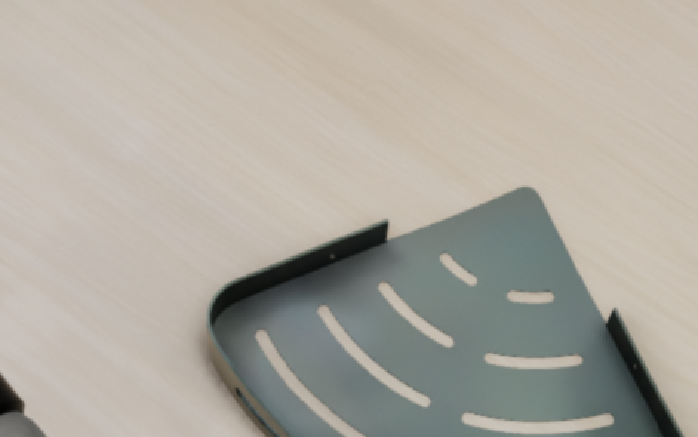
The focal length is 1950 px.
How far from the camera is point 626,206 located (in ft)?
3.944

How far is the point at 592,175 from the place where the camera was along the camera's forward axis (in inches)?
47.60

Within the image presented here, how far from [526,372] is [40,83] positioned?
1.161 feet

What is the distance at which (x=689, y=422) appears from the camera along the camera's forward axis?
1155mm

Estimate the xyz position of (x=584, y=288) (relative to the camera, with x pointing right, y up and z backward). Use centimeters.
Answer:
(14.2, -4.2, -118.1)

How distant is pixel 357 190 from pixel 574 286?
144mm

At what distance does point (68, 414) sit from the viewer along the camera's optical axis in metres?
1.149

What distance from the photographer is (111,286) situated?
3.864 ft

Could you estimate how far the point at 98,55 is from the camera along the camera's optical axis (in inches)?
48.50

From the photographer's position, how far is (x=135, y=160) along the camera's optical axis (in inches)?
47.52

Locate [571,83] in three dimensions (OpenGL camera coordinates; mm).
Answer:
(139, 84, -1231)

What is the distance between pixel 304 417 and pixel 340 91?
0.213 m

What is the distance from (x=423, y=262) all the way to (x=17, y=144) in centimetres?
26.4

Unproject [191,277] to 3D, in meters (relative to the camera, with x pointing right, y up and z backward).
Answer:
(-0.095, -0.036, -1.181)

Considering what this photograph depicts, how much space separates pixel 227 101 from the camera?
48.12 inches

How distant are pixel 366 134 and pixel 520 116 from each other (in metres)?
0.097

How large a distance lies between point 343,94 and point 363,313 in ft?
0.477

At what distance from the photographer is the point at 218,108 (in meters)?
1.220
